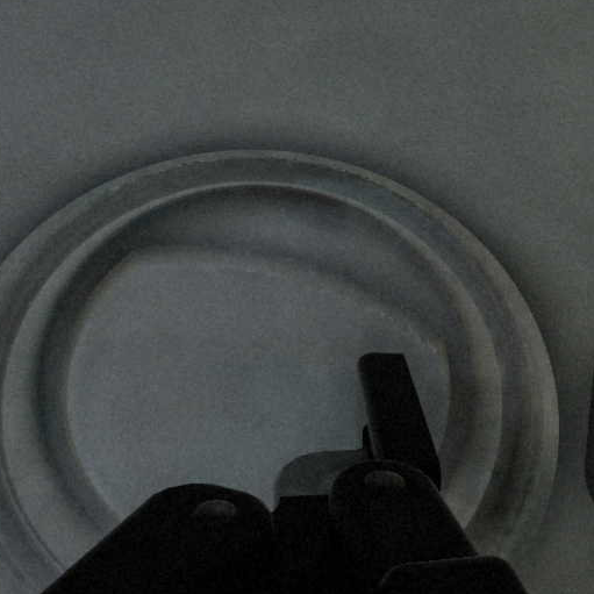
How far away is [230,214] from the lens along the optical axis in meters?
0.185

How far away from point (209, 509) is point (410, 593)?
0.090 feet

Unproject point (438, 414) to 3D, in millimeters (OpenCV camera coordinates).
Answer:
(24, 20, 194)

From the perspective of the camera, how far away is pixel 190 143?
0.182 metres

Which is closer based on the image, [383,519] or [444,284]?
[383,519]

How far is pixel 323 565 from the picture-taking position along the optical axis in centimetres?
12.1

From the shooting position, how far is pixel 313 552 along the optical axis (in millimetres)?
124

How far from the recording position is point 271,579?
11.9cm

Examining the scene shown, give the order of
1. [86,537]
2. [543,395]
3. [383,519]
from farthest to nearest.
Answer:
[86,537]
[543,395]
[383,519]

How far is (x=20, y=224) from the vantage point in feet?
0.611

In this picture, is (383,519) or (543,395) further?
(543,395)

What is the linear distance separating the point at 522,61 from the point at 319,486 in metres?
0.080

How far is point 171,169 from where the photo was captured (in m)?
0.172

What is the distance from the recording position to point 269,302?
0.606ft

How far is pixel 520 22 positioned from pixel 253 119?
4.4cm

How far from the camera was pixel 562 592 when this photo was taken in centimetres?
20.9

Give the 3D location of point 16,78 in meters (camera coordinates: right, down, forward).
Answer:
(-0.043, -0.034, 0.179)

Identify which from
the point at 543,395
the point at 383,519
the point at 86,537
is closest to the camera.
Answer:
the point at 383,519

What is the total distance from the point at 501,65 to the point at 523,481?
0.219ft

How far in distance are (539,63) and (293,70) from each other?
3.9cm

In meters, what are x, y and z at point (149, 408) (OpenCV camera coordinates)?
(-0.024, 0.018, 0.193)
